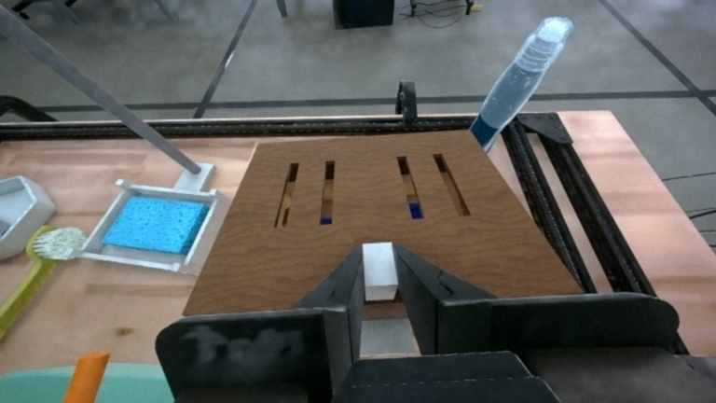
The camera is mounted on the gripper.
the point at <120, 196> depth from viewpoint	269mm
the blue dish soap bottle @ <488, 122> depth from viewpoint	216mm
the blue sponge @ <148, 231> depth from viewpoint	249mm
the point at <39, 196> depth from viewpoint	286mm
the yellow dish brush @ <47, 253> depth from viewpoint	236mm
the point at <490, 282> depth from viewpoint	107mm
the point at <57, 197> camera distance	304mm
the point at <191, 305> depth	107mm
